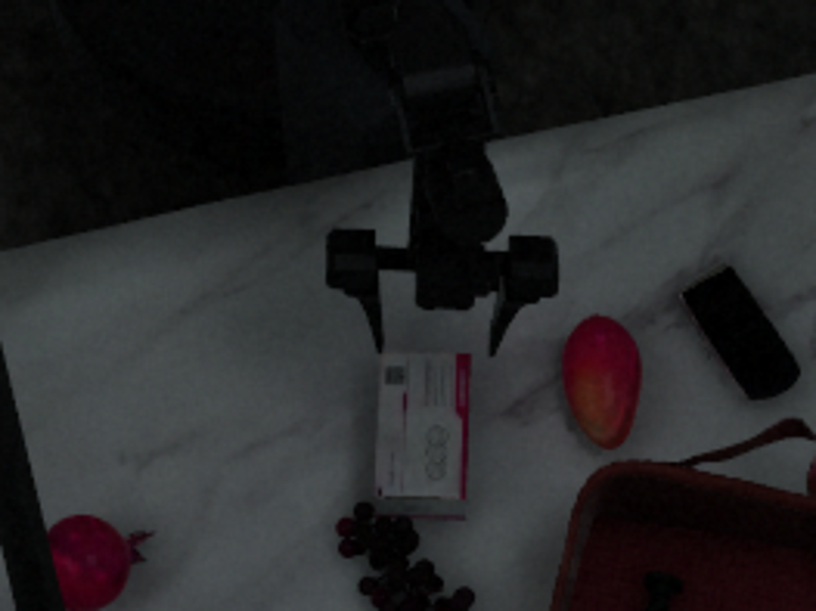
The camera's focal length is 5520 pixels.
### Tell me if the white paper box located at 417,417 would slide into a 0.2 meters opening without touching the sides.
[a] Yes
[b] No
[a]

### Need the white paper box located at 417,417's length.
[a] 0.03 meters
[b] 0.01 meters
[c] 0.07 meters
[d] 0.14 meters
[d]

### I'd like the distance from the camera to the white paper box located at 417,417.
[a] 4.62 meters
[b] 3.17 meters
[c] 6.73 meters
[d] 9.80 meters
[a]

